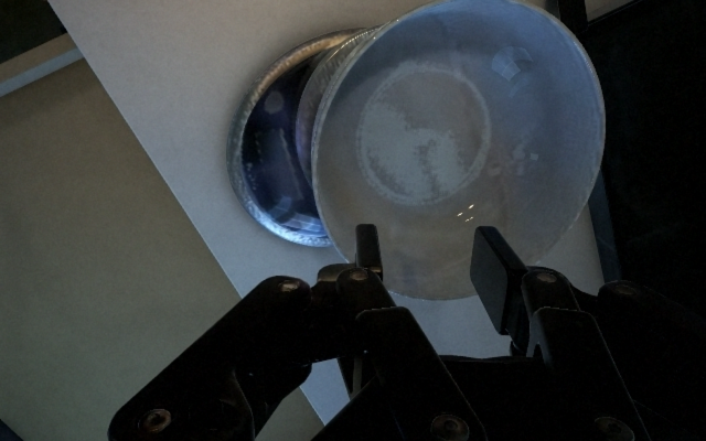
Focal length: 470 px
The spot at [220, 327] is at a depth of 10.3 cm.
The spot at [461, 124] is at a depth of 33.1 cm.
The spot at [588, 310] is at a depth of 12.3 cm.
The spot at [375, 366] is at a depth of 9.2 cm.
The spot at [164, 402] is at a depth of 8.2 cm.
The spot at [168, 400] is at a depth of 8.2 cm.
